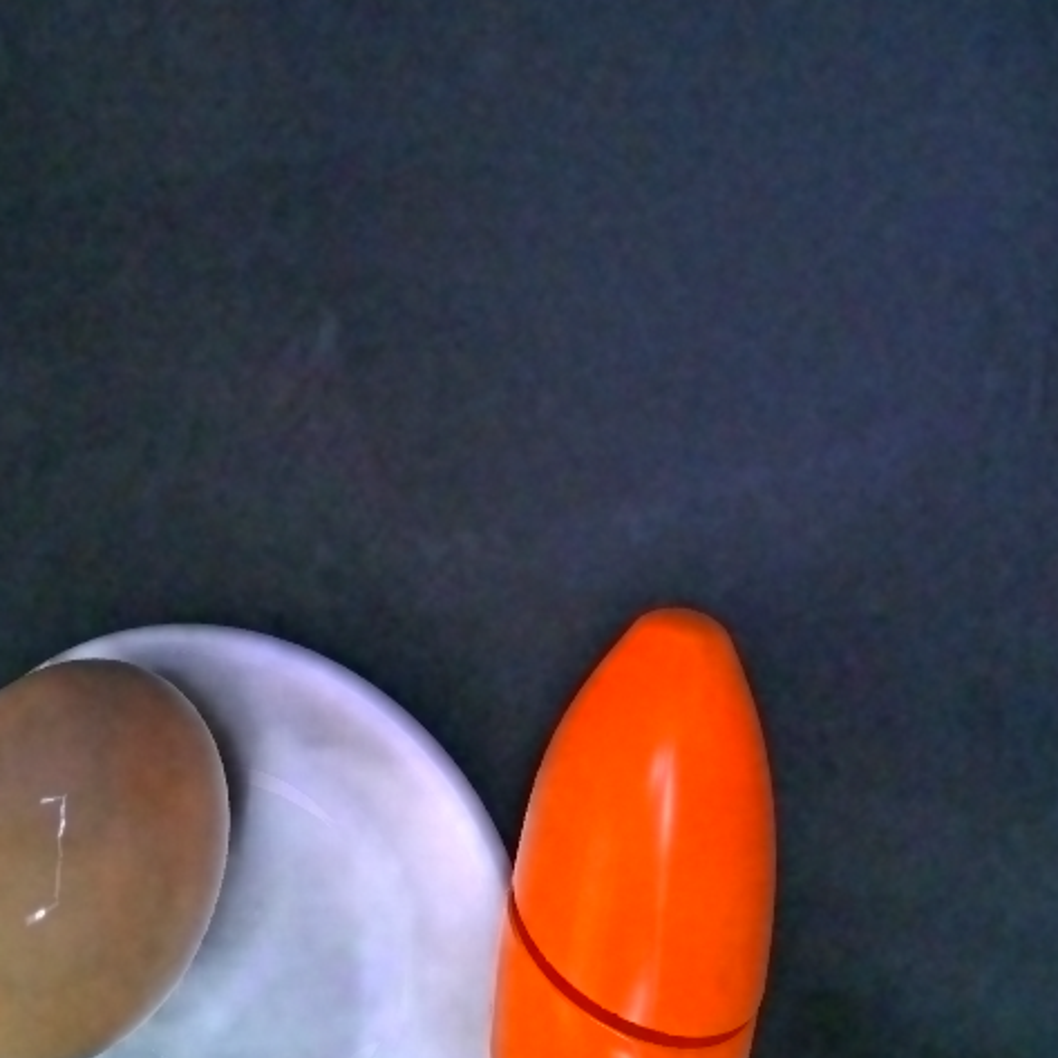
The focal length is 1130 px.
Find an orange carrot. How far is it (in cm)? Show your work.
Pixel: (622, 949)
Endpoints: (508, 890), (773, 917)
Size in the image = √((773 - 508)² + (917 - 890)²) = 266 px
True size ≈ 3.3 cm
Depth = focal length × true size / size in the image = 1130 × 3.3 / 266 = 14.0 cm
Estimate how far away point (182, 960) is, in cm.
15.4
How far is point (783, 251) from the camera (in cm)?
14.8
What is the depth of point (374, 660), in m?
0.170
